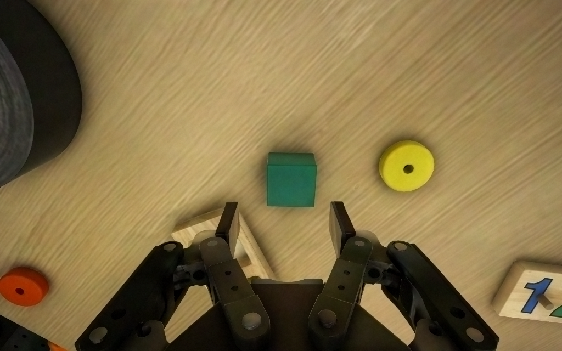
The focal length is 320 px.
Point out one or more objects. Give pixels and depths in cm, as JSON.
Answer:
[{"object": "green cube", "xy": [292, 169], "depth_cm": 21.5}, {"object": "wooden number board", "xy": [532, 291], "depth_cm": 27.3}, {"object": "orange disc", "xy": [21, 290], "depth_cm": 28.1}, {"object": "yellow disc", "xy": [395, 155], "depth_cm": 22.6}]

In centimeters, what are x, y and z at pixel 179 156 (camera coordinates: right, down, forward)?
(-7.5, -1.4, 23.8)

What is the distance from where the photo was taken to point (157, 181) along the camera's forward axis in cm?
24.6

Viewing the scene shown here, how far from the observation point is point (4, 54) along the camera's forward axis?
0.164 meters

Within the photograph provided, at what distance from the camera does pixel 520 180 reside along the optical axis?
0.805 ft

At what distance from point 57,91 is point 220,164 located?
0.358 ft

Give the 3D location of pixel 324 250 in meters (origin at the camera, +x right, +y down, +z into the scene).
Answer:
(0.036, 0.064, 0.272)

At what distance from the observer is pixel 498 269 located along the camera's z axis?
280mm

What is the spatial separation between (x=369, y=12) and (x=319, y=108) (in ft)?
0.214

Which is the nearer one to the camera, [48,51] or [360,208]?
[48,51]

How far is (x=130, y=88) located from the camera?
0.218 meters

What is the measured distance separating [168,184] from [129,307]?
0.138m

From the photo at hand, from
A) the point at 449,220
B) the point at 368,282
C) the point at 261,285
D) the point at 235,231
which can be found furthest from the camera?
the point at 449,220

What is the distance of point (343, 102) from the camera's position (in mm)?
222

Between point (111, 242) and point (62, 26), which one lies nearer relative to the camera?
point (62, 26)

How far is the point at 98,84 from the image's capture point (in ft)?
0.712

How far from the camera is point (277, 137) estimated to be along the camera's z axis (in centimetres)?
23.2

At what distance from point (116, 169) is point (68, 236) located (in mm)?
79
